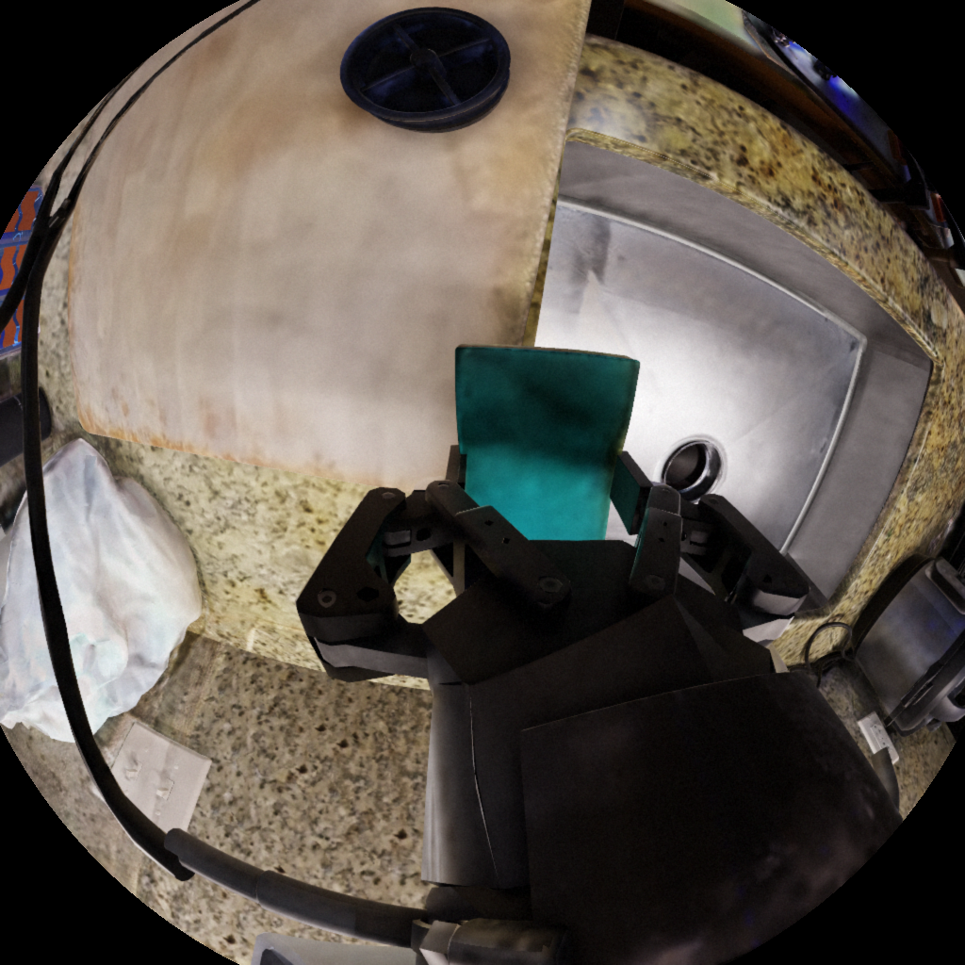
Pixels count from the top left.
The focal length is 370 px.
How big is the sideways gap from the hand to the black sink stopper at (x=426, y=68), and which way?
It's 5.1 centimetres to the left.
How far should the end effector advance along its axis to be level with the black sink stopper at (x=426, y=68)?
Looks like 1.3 centimetres.
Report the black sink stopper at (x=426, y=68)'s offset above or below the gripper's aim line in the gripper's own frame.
Roughly 19.9 centimetres up.
